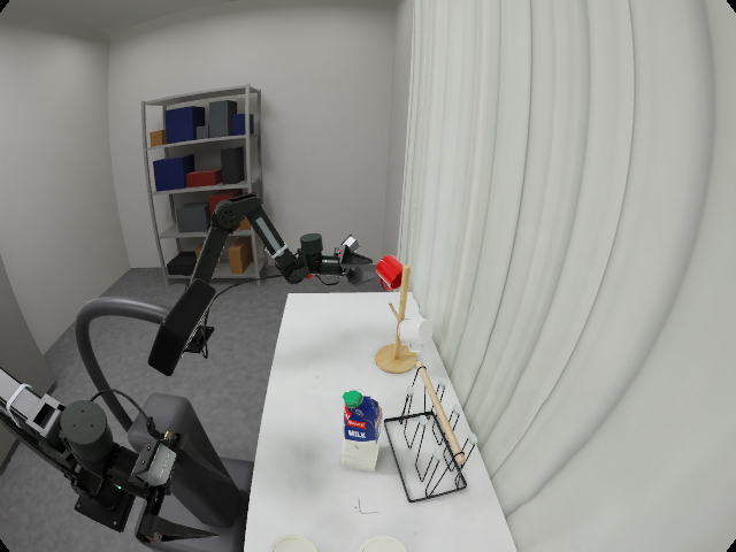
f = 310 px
The camera is separated from the black wire cup rack near (x=458, y=411) by 22in.
Straight-line distance, the red mug near (x=385, y=269) to the black wire cup rack near (x=458, y=411): 16in.
The camera depth at the wooden mug tree near (x=396, y=362) is 35in.
The 3D distance between the white mug near (x=422, y=329) and the wooden mug tree near (x=396, y=362) comes to 7in.
